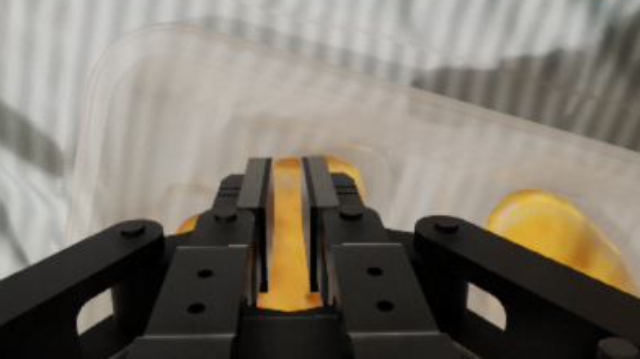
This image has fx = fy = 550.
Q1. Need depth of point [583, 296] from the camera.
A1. 3.6 inches

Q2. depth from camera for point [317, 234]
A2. 4.9 inches

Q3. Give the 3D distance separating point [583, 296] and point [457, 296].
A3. 1.0 inches

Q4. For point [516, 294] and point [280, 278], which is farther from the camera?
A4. Point [280, 278]

